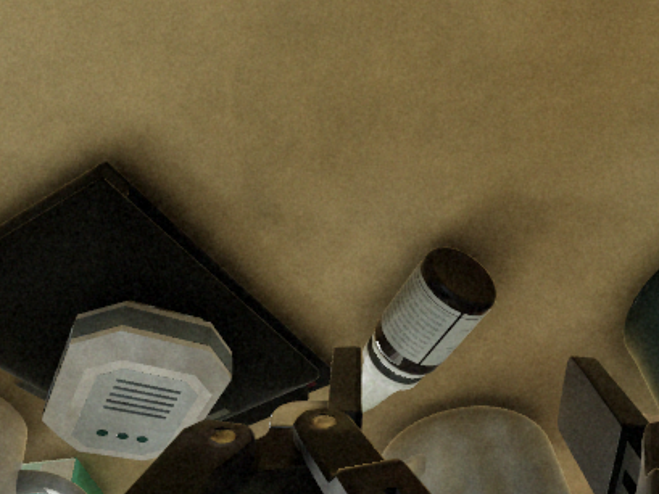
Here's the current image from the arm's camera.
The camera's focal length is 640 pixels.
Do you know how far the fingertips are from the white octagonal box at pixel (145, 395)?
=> about 88 millimeters
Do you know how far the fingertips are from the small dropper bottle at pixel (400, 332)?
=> about 36 millimeters
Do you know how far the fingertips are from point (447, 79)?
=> about 77 millimeters
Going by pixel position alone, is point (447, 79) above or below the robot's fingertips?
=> above
